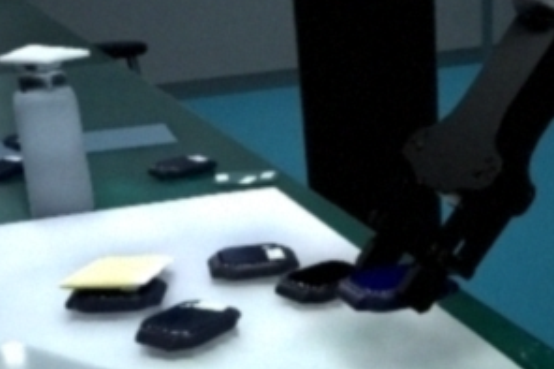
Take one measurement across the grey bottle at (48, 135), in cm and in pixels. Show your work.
True size ~ 11.7 cm
Edge pixels: (30, 64), (68, 213)
Size in the image = sqrt((68 - 30)**2 + (213 - 64)**2) = 154 px
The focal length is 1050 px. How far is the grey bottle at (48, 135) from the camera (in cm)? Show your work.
Distance = focal length * true size / size in the image = 1050 * 11.7 / 154 = 79.8 cm
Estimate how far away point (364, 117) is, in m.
0.93
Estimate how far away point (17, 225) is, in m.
0.81
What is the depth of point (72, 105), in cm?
80.6
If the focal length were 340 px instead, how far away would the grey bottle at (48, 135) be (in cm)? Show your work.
Distance = focal length * true size / size in the image = 340 * 11.7 / 154 = 25.8 cm
